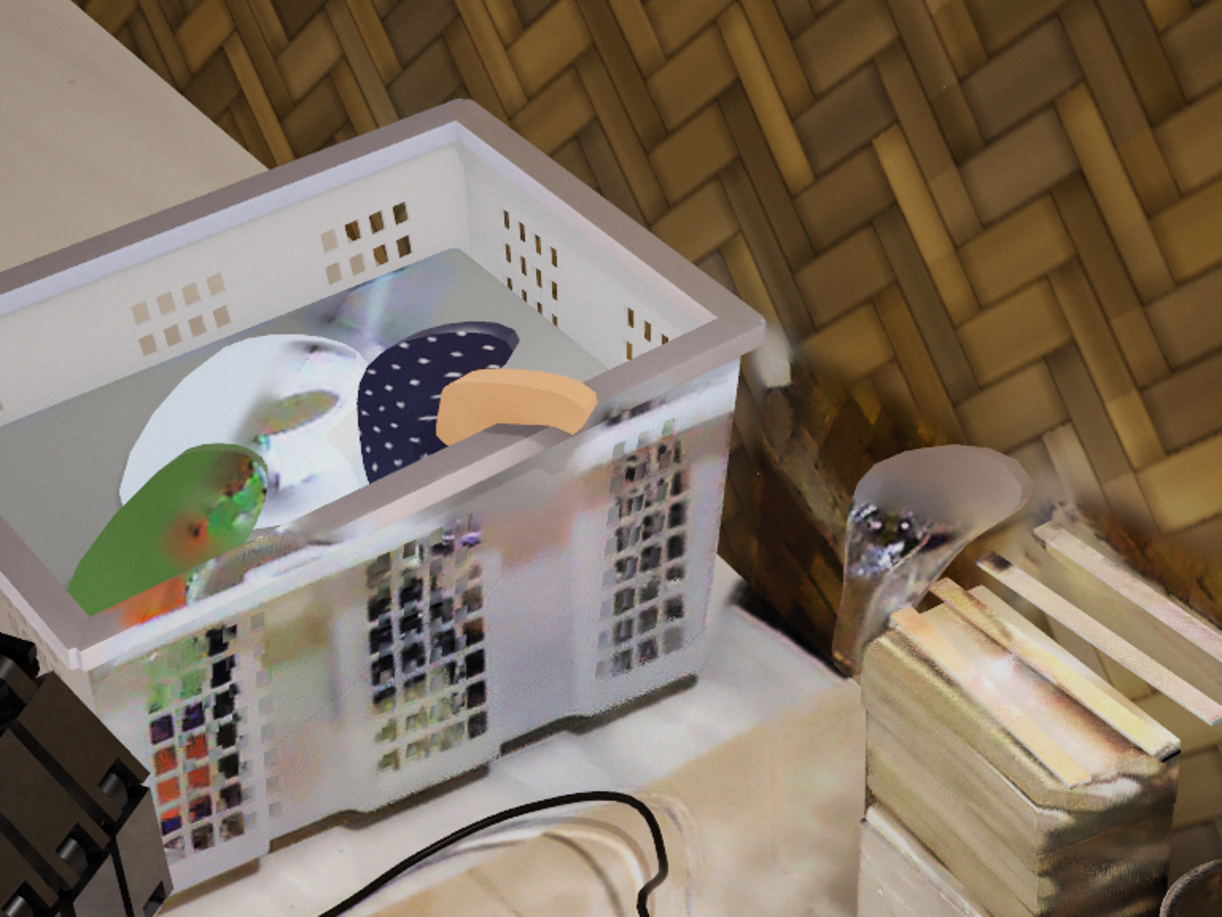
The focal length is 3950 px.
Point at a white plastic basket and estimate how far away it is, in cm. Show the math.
Pixel: (460, 515)
Edges: (256, 175), (501, 757)
Span in pixels = √((501 − 256)² + (757 − 175)²) = 631 px
Real span ≈ 30.4 cm
Depth = focal length × real span / span in pixels = 3950 × 30.4 / 631 = 190.3 cm
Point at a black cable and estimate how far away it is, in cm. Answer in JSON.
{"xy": [642, 809], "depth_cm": 177.1}
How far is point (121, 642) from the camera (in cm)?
164.0
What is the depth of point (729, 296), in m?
1.803
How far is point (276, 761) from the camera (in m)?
1.768
